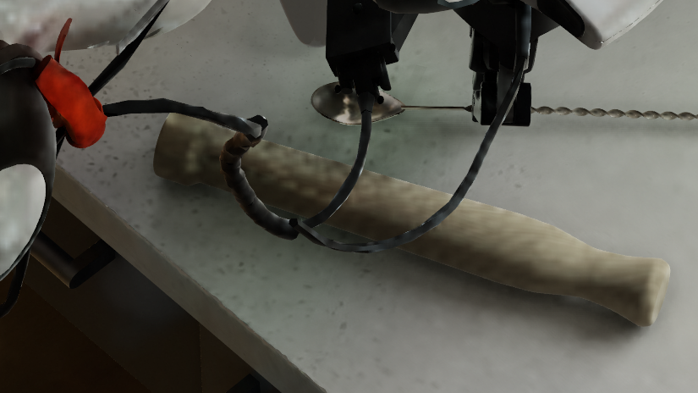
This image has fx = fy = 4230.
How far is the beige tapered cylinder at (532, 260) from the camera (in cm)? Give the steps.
Physical span ≈ 3.8 cm
Endpoints: (524, 289), (545, 222)
Span in the image = √((545 - 524)² + (289 - 222)²) = 70 px
Depth = focal length · physical span / span in the image = 4230 · 3.8 / 70 = 229.6 cm
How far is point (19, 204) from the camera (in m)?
1.743
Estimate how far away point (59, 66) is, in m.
1.773
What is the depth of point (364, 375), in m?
2.260
